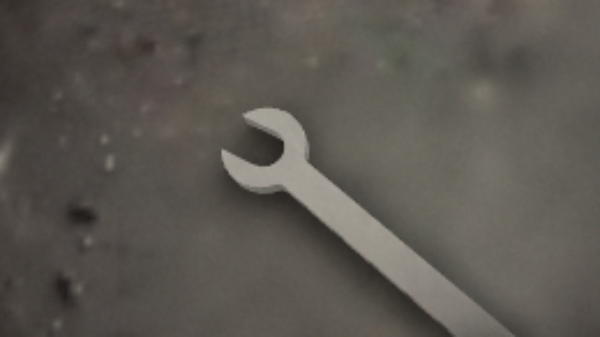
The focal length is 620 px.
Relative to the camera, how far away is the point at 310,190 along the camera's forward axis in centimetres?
19.3

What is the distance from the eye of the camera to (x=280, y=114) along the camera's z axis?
0.204m

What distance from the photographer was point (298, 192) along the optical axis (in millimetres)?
194

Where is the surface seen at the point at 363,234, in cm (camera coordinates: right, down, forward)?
(1.9, 2.0, 18.5)

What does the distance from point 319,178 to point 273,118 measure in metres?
0.027

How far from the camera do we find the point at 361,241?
0.184 meters

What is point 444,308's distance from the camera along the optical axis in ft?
0.567

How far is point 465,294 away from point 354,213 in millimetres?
40

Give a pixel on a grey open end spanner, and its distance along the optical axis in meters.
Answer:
(324, 195), 0.192 meters

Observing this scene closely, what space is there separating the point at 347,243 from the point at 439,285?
3.1cm

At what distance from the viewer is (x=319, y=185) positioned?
19.3 cm

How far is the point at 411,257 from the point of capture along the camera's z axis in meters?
0.180

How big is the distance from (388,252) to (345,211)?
1.9 centimetres

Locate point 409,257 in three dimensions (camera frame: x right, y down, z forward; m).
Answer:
(0.032, 0.026, 0.180)

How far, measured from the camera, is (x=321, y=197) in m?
0.192
